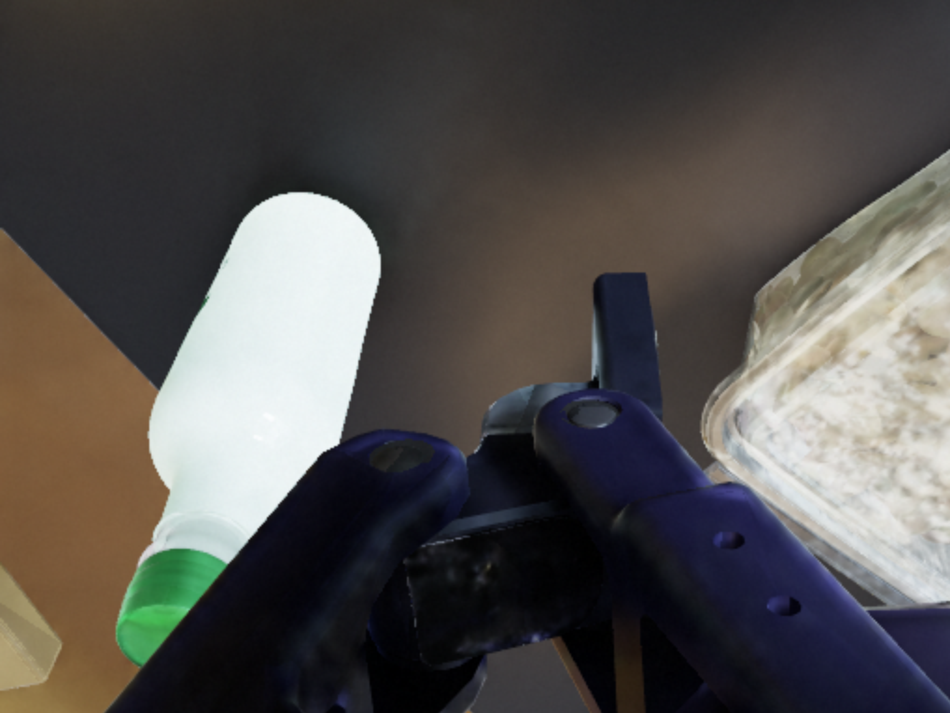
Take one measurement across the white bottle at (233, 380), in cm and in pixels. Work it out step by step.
Physical size ≈ 4.6 cm
Edge pixels: (172, 365), (346, 409)
Size in pixels = √((346 − 172)² + (409 − 365)²) = 179 px
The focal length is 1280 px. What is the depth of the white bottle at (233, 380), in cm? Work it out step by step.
Distance = focal length × physical size / size in pixels = 1280 × 4.6 / 179 = 32.9 cm
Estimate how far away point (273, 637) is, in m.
0.095
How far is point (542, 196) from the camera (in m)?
0.404
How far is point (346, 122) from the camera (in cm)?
38.9
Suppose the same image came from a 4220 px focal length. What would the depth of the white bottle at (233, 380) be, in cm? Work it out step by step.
Distance = focal length × physical size / size in pixels = 4220 × 4.6 / 179 = 108.4 cm
